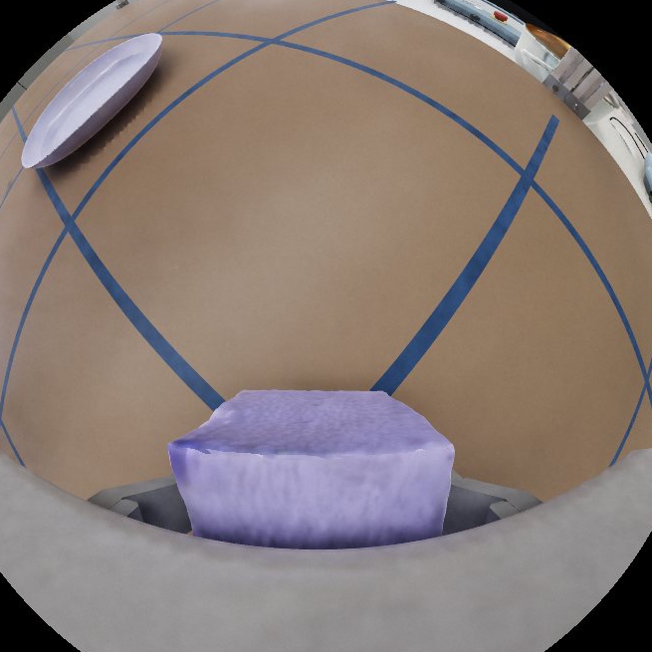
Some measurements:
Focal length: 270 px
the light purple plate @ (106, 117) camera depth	12.7 cm
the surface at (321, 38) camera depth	15.0 cm
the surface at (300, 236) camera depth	13.4 cm
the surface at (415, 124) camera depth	14.0 cm
